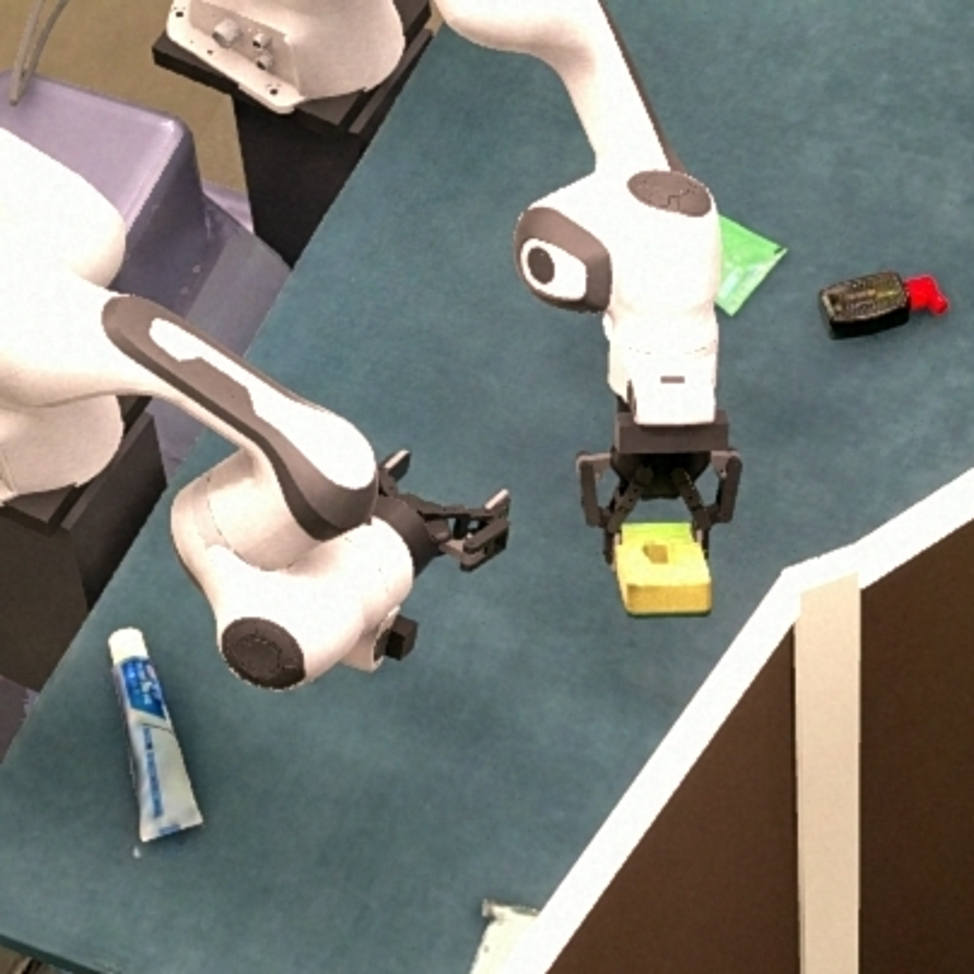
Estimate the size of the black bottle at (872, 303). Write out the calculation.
Physical size ~ 8.3 cm
Endpoints: (822, 316), (910, 294)
Size in pixels = sqrt((910 - 822)**2 + (316 - 294)**2) = 91 px
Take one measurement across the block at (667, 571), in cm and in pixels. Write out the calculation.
Physical size ~ 7.5 cm
Endpoints: (617, 571), (708, 571)
Size in pixels = 708 - 617 = 91 px
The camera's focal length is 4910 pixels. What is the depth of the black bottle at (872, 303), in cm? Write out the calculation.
Depth = focal length * physical size / size in pixels = 4910 * 8.3 / 91 = 447.8 cm
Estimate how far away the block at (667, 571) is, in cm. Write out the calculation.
Depth = focal length * physical size / size in pixels = 4910 * 7.5 / 91 = 404.7 cm
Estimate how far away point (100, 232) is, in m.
4.021
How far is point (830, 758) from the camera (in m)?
3.248
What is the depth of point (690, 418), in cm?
395.9
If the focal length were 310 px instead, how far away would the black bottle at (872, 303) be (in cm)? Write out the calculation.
Depth = focal length * physical size / size in pixels = 310 * 8.3 / 91 = 28.3 cm
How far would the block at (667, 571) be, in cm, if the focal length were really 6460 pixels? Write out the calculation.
Depth = focal length * physical size / size in pixels = 6460 * 7.5 / 91 = 532.4 cm
